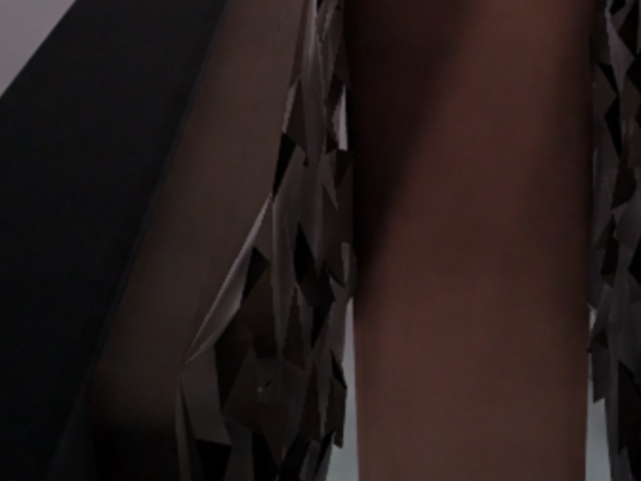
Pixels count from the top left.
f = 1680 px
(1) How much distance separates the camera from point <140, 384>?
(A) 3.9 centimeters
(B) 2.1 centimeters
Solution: A
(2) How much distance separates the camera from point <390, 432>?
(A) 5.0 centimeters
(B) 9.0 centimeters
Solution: B
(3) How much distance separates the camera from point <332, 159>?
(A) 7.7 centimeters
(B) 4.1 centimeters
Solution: A
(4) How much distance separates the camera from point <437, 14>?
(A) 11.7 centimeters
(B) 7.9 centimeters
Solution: B
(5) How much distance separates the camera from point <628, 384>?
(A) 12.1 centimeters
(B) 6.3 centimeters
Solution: B
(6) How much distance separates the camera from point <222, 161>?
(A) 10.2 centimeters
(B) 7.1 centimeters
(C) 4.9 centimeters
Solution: C
